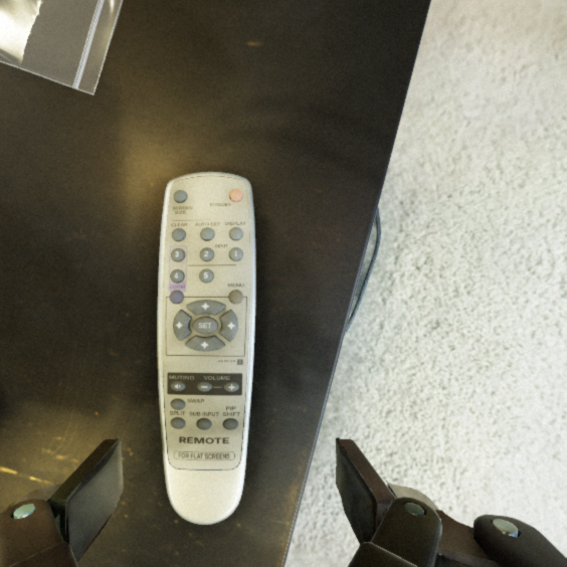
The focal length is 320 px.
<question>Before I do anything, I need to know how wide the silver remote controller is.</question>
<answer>4.5 cm</answer>
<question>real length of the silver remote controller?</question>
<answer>16.6 cm</answer>
